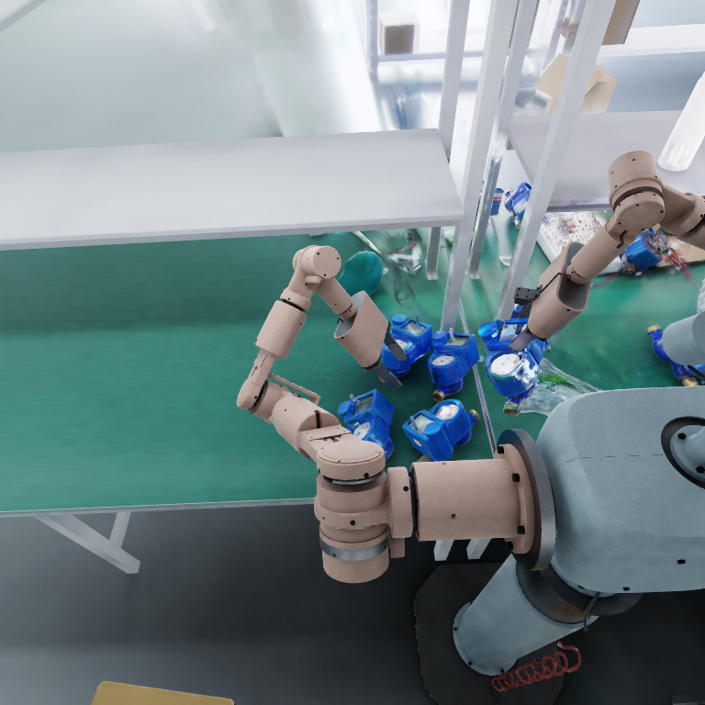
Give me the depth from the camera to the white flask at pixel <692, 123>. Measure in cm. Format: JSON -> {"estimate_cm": 93.7}
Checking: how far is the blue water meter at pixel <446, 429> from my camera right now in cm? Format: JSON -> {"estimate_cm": 103.5}
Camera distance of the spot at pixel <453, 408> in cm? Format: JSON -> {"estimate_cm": 109.4}
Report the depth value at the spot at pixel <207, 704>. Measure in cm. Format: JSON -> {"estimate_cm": 107.4}
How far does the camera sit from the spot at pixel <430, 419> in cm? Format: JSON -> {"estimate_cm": 106.5}
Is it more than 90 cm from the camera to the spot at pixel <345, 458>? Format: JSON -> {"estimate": false}
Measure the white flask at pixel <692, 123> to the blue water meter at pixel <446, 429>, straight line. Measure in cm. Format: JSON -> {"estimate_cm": 81.6}
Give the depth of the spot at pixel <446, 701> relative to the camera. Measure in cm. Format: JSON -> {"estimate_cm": 138.1}
